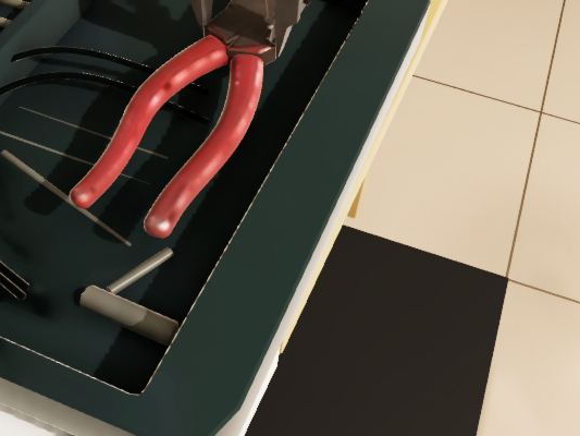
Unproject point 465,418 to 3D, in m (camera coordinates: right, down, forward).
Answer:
(0.285, 0.325, 1.315)

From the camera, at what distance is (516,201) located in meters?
1.607

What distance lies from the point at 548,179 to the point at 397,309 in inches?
18.40

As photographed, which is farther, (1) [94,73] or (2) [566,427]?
(2) [566,427]

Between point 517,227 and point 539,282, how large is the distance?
0.128m

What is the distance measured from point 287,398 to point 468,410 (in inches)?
11.68

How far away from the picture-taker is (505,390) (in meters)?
1.351

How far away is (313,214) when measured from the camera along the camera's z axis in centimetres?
38.0

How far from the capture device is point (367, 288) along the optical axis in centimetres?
145.2

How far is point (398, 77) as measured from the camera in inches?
18.19

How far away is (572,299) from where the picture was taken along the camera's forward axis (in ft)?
4.840

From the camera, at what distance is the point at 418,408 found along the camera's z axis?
131.9 centimetres

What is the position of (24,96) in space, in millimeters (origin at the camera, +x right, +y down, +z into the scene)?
(-150, -68, 452)

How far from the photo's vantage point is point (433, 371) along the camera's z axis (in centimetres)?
136.2

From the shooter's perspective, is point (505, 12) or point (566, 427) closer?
point (566, 427)

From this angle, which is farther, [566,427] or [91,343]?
[566,427]

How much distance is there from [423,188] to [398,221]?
0.344ft
